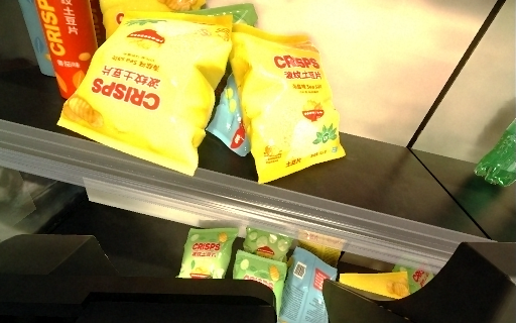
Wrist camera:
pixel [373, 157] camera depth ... 439 millimeters
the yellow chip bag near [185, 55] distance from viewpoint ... 268 millimeters
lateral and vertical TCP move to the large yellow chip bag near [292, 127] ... 36 millimeters right and 53 millimeters up
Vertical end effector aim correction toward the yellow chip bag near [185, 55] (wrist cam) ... up
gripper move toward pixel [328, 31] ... 112 millimeters right, 194 millimeters up and 378 millimeters forward
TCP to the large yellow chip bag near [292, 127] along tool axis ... 206 millimeters
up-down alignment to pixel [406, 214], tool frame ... 55 millimeters down
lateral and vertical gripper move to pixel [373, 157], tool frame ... 207 millimeters right and 29 millimeters down
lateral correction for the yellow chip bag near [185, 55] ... 97 millimeters left
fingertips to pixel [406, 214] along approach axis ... 161 millimeters
